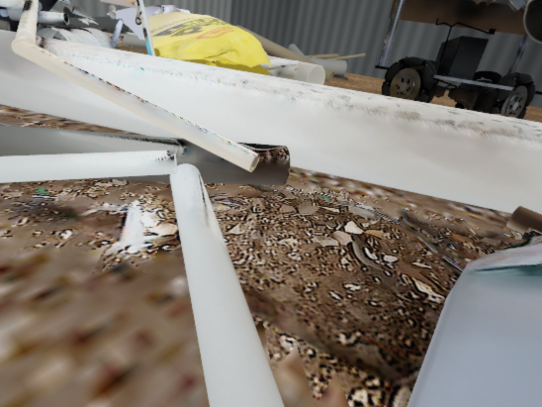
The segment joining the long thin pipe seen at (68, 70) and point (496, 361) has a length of 17.3 inches.
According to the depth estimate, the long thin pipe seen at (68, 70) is 13.4 inches from the camera.
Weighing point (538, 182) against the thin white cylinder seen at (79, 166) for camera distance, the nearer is the thin white cylinder seen at (79, 166).
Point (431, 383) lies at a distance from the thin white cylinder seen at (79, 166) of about 11.4 inches.
